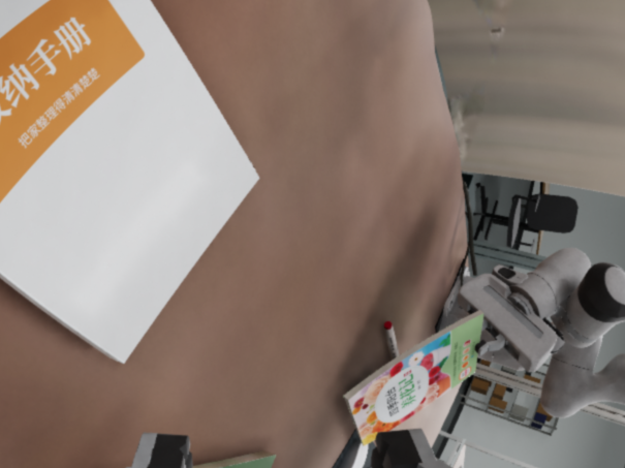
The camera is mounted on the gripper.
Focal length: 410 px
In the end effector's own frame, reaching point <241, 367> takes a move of 23 millimeters left, 127 millimeters down and 232 millimeters forward.
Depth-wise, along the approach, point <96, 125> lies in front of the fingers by 114 millimeters.
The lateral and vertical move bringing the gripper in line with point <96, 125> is 93 millimeters left and 99 millimeters up.
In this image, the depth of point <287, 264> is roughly 404 millimeters.
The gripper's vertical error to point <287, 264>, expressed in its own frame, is 42 millimeters down.
